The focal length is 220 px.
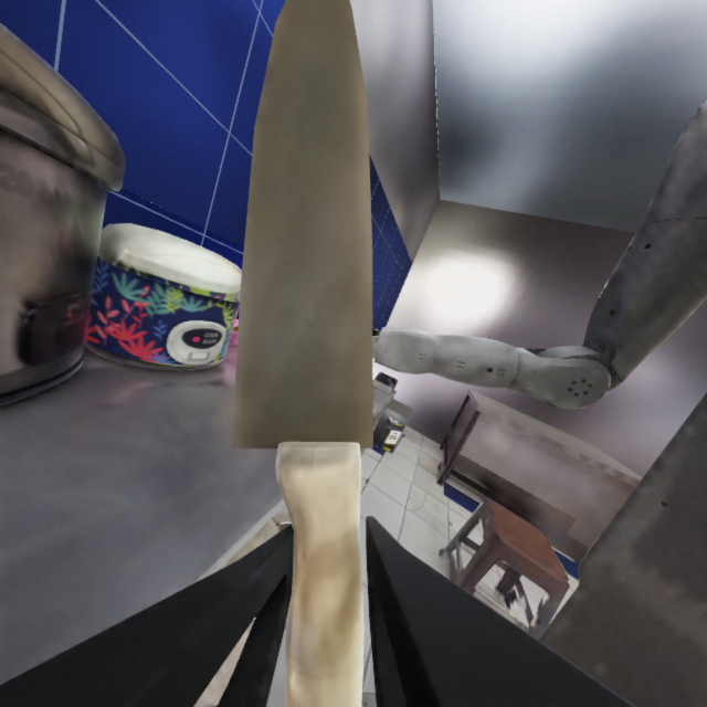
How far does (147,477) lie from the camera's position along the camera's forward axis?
256mm

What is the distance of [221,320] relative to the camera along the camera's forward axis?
517 mm

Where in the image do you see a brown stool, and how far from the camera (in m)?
[526, 549], 0.901 m

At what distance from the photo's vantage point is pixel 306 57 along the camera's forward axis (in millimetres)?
103

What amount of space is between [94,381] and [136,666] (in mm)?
528

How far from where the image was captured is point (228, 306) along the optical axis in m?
0.52

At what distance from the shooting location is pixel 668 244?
0.33 metres

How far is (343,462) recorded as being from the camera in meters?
0.08

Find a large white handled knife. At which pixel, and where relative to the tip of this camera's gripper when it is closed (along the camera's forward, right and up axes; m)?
(326, 161), offset (0.013, -0.004, 0.157)

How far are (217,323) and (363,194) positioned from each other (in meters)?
0.52

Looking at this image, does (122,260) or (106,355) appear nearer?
(122,260)

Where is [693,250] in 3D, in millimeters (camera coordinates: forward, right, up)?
(317, 494, 150)

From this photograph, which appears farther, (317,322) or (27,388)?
(27,388)

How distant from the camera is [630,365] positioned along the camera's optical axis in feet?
1.28

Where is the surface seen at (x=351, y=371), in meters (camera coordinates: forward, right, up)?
(0.088, -0.001, -0.007)

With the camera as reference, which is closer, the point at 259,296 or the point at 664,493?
the point at 259,296

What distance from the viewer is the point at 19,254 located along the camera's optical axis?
0.753 ft

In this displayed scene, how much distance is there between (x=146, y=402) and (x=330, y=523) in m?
0.45

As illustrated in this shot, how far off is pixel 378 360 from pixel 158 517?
388 millimetres
